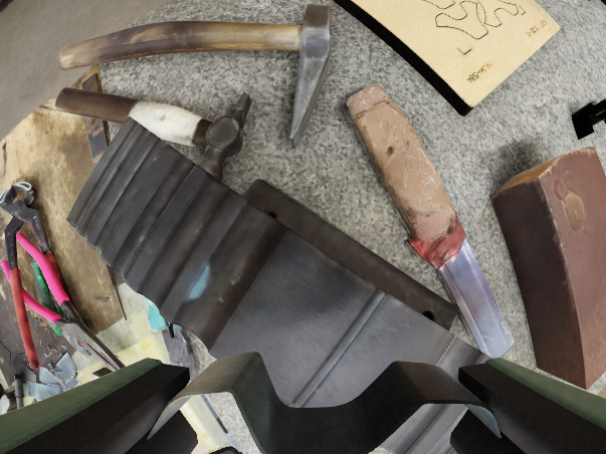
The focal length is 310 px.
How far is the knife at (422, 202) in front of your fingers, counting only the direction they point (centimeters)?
Roughly 12.9 centimeters.
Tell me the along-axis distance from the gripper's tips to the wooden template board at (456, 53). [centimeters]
Roughly 12.8 centimeters.
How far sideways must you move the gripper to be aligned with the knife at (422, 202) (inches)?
Right by 2.7 inches.
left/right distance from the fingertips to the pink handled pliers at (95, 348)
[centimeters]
Left by 19.6 centimeters.
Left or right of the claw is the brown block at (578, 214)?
Right.
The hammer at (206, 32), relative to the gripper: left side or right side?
Left.
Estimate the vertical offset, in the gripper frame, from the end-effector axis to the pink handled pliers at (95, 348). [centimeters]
Down by 4.9 centimeters.
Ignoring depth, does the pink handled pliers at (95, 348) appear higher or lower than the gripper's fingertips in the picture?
Higher.
